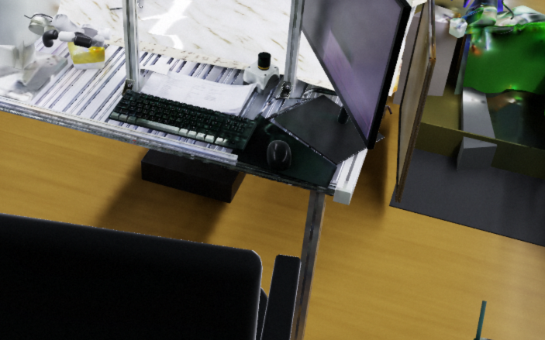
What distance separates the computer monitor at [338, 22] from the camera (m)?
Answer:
1.90
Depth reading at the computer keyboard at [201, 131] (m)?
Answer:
2.02
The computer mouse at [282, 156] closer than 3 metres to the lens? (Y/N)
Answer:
Y
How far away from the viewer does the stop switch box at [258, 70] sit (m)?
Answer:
2.19
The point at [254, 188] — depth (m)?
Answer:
3.02
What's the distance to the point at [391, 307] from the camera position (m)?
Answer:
2.62
